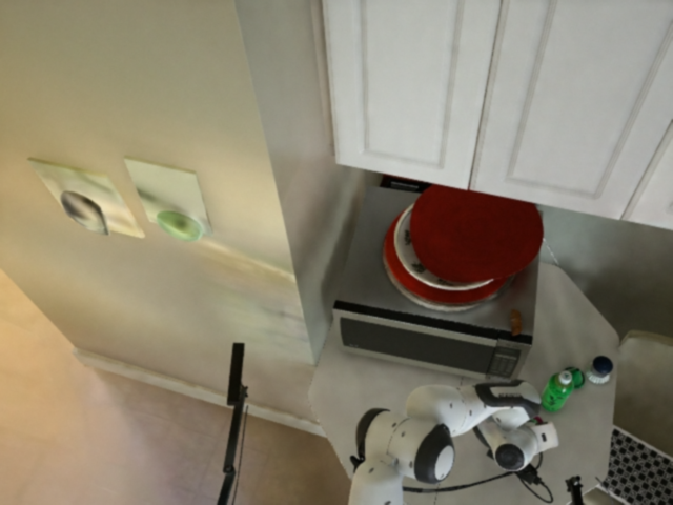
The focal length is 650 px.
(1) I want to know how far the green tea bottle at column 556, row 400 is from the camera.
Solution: Maybe 6.0 feet.
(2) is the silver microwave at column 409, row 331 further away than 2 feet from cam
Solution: Yes.
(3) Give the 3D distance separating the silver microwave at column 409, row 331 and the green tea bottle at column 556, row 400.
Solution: About 1.5 feet.
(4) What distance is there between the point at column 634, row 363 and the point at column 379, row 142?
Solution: My estimate is 3.9 feet.
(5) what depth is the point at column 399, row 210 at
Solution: The camera is 6.5 feet from the point at column 399, row 210.
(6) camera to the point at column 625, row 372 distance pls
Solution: 6.9 feet, roughly.
